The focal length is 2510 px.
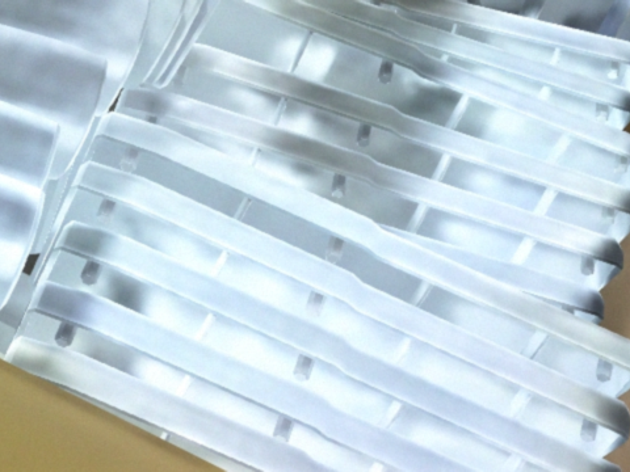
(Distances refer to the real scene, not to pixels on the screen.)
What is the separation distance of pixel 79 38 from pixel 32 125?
5.4 cm

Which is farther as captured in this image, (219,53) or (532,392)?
(219,53)

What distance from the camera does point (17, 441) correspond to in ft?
2.32

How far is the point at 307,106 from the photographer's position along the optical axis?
1066mm

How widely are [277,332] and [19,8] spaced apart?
176 mm

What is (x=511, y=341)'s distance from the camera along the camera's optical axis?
0.95 metres

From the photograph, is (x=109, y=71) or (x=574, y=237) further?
(x=574, y=237)

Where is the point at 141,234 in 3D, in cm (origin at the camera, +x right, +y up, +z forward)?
(-6.4, 0.1, 91.9)

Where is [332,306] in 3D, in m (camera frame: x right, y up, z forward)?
(0.006, -0.026, 0.920)

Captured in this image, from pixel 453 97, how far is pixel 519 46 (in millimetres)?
60

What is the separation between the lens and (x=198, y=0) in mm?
978

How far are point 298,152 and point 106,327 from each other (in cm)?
19.7

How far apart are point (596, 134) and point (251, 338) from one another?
0.23 metres

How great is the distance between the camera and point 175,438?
2.837 ft

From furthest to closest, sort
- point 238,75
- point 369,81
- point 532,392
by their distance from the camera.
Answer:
point 369,81, point 238,75, point 532,392

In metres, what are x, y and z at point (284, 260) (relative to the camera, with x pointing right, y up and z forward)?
(-0.011, -0.009, 0.881)

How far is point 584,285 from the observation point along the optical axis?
40.37 inches

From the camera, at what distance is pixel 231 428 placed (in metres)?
0.83

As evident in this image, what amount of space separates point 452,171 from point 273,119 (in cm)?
8.2

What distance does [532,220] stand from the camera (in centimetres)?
103.0

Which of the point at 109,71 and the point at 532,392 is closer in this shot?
the point at 532,392

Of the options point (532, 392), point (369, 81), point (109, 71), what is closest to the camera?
point (532, 392)

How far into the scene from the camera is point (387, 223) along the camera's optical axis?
1.07 meters
